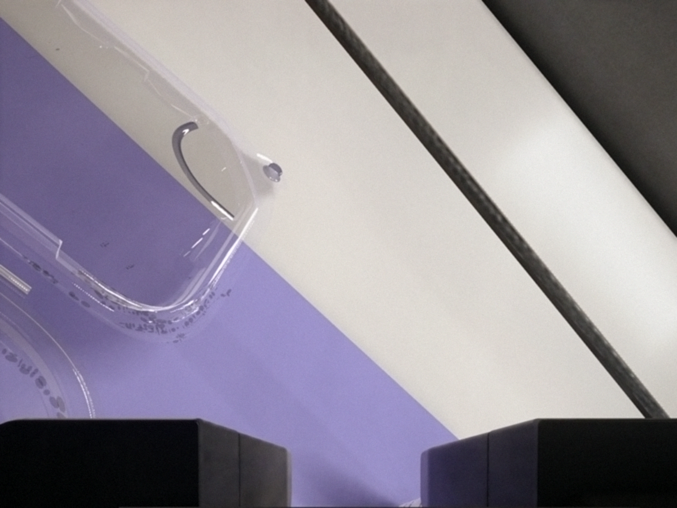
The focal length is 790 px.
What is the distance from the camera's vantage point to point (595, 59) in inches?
21.95

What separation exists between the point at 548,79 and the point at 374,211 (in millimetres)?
253

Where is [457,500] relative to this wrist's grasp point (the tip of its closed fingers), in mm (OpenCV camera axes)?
(16, -5, -35)

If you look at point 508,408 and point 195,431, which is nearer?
point 195,431

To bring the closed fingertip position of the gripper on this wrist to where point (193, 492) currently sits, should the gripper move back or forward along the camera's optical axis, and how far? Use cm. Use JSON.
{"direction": "back", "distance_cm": 7.0}

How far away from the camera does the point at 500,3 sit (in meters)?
0.579

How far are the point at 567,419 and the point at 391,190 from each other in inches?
12.66

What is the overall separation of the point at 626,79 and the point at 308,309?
13.12 inches

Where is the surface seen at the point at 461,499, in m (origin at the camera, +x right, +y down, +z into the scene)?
(0.021, 0.041, 0.131)

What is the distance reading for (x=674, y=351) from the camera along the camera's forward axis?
495mm

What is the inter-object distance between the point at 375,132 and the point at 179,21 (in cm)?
11.8

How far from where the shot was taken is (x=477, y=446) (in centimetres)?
12.2

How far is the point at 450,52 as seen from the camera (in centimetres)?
51.4

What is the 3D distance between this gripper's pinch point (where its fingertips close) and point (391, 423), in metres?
0.173

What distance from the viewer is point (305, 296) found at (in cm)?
34.9

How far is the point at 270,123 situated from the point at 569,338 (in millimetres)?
205

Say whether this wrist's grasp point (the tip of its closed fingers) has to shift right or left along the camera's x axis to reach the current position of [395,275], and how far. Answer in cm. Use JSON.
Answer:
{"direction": "right", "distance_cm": 2.4}

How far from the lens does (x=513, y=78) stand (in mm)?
544

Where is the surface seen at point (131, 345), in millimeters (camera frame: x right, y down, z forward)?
(-76, 34, 288)

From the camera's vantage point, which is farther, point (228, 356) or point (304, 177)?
point (304, 177)

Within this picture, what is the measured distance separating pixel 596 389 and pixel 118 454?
37.9 centimetres

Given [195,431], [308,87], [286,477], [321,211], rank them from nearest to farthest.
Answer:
[195,431]
[286,477]
[321,211]
[308,87]

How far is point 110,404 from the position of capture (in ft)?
0.898

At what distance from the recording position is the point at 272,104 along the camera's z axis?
0.395 metres

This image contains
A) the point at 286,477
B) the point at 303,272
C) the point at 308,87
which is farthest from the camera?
the point at 308,87

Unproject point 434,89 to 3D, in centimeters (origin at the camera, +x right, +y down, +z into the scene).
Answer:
(5.9, -10.1, 48.3)

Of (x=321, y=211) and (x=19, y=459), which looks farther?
(x=321, y=211)
